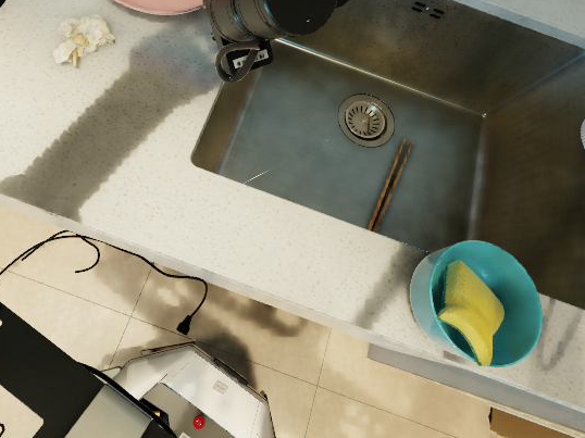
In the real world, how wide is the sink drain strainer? roughly 7.6 cm
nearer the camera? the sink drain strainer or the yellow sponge the yellow sponge
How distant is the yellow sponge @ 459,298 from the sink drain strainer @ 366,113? roughly 45.5 cm
